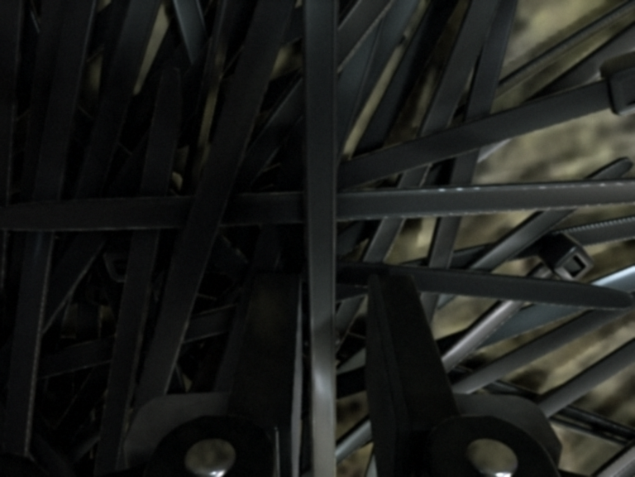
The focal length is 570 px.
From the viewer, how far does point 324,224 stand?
8.4 cm

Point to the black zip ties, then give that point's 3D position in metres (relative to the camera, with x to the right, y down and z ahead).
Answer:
[460,127], at (0.022, -0.017, 0.088)

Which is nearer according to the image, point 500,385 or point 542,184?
point 542,184

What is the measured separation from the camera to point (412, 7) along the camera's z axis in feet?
0.295

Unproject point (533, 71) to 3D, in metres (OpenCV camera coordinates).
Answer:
(0.038, -0.029, 0.099)

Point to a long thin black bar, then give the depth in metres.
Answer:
(321, 100), 0.077 metres

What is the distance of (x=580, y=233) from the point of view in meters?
0.105

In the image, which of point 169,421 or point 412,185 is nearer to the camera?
point 169,421

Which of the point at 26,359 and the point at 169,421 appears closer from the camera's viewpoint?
the point at 169,421

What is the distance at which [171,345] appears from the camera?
0.303 feet

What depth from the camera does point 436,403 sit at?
2.51 inches

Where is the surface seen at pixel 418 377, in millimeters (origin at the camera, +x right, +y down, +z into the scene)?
(12, 17, 68)

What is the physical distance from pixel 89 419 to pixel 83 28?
8.6cm

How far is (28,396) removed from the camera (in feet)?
0.326

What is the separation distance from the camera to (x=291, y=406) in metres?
0.063

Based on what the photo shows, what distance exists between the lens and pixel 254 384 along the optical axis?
0.067 m

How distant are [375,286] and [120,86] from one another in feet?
0.172

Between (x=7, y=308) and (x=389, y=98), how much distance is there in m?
0.082

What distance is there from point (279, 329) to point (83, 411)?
0.070 m
